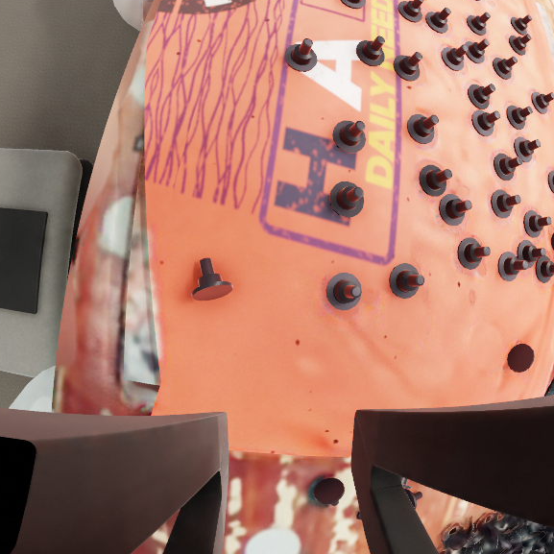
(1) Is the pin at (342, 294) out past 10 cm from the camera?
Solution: Yes
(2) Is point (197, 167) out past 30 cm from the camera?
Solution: No
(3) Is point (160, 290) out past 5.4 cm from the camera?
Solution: Yes
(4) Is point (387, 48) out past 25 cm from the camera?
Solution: No
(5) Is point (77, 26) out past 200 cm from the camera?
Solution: No
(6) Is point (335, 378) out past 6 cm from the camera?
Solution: Yes
